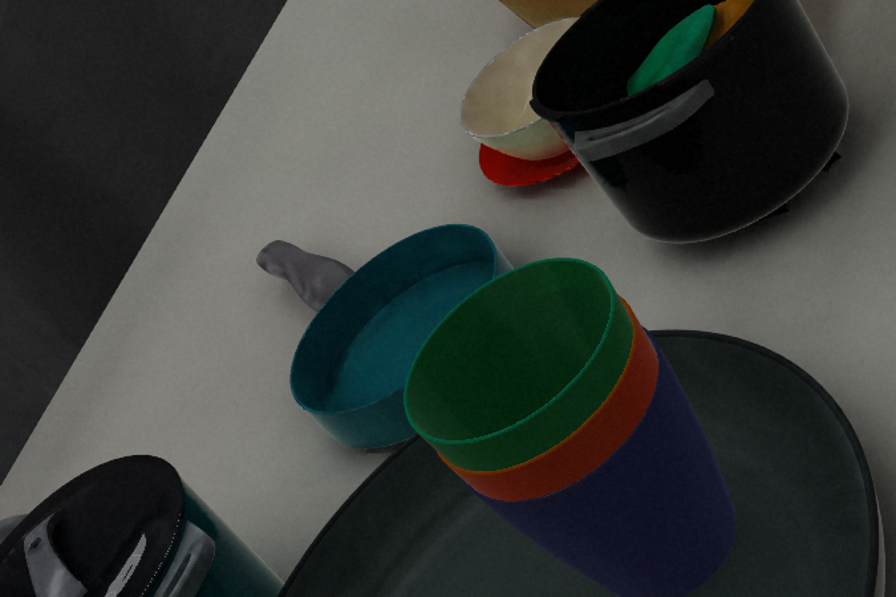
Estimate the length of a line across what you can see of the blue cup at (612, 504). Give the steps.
Physical span ≈ 6.3 cm
Edge pixels: (553, 555), (702, 429)
Span in the image = √((702 − 553)² + (555 − 429)²) = 195 px
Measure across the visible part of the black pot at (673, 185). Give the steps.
Physical span ≈ 10.8 cm
Edge pixels: (593, 177), (801, 4)
Span in the image = √((801 − 593)² + (177 − 4)²) = 271 px
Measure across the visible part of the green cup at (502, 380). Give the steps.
Physical span ≈ 7.8 cm
Edge pixels: (435, 448), (606, 277)
Span in the image = √((606 − 435)² + (448 − 277)²) = 242 px
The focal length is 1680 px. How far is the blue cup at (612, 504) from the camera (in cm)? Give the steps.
Depth = focal length × physical span / span in the image = 1680 × 6.3 / 195 = 54.3 cm
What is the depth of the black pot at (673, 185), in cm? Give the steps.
Depth = focal length × physical span / span in the image = 1680 × 10.8 / 271 = 67.0 cm
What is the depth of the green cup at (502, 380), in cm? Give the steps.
Depth = focal length × physical span / span in the image = 1680 × 7.8 / 242 = 54.1 cm
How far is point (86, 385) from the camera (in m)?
0.93
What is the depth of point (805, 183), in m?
0.68
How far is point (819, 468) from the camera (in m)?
0.57
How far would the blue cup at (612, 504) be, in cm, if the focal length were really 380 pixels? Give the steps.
Depth = focal length × physical span / span in the image = 380 × 6.3 / 195 = 12.3 cm
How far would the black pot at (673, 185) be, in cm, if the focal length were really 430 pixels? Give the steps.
Depth = focal length × physical span / span in the image = 430 × 10.8 / 271 = 17.1 cm
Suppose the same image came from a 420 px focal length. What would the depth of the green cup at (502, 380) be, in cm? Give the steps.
Depth = focal length × physical span / span in the image = 420 × 7.8 / 242 = 13.5 cm
